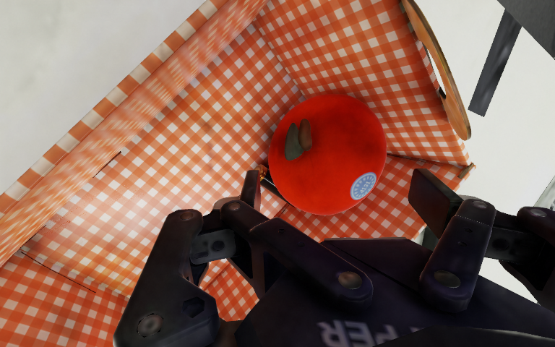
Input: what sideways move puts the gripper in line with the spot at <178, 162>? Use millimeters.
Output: left: 103 millimeters
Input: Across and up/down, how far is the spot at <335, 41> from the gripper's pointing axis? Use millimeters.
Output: right: 1 millimeter, then up: 74 millimeters
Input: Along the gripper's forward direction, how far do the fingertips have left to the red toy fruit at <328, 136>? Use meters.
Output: 0.008 meters
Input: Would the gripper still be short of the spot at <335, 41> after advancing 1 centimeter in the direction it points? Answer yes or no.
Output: yes
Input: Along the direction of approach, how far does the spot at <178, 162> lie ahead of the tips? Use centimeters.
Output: 2.4 centimeters
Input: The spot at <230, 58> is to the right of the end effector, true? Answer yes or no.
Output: no
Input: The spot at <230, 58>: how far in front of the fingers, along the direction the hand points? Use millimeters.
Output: 50 millimeters
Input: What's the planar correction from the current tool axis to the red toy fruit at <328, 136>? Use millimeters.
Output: left: 2 millimeters, then up: 21 millimeters
